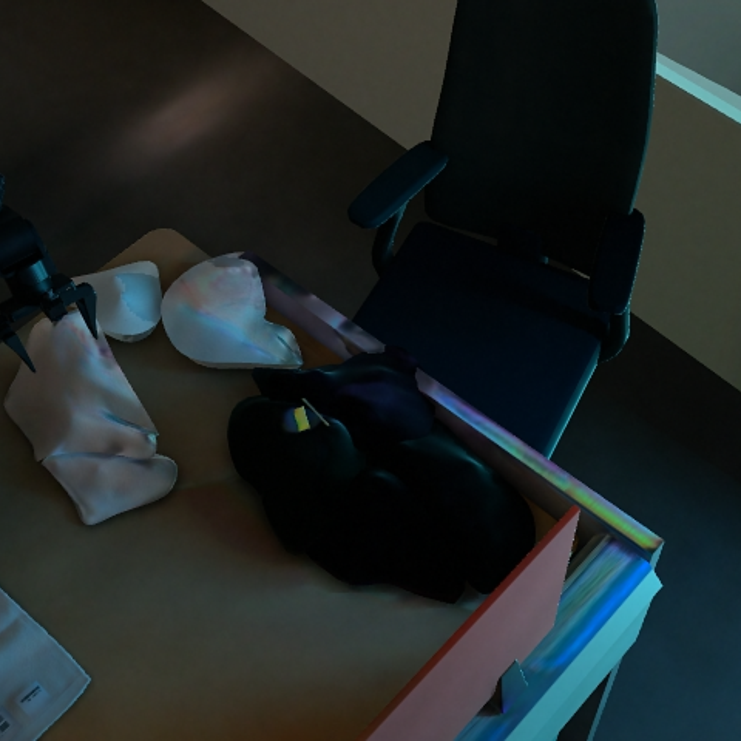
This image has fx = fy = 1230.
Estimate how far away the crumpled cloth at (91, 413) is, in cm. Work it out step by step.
True size ≈ 18.0 cm
Edge pixels: (32, 446), (134, 391)
Size in the image = √((134 − 32)² + (446 − 391)²) = 116 px
Depth = focal length × true size ÷ size in the image = 1230 × 18.0 ÷ 116 = 190.9 cm
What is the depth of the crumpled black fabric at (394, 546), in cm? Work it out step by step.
True size ≈ 20.5 cm
Edge pixels: (338, 508), (462, 592)
Size in the image = √((462 − 338)² + (592 − 508)²) = 150 px
Depth = focal length × true size ÷ size in the image = 1230 × 20.5 ÷ 150 = 168.1 cm
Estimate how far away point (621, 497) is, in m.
2.62
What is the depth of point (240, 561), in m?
1.73
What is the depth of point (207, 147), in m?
3.31
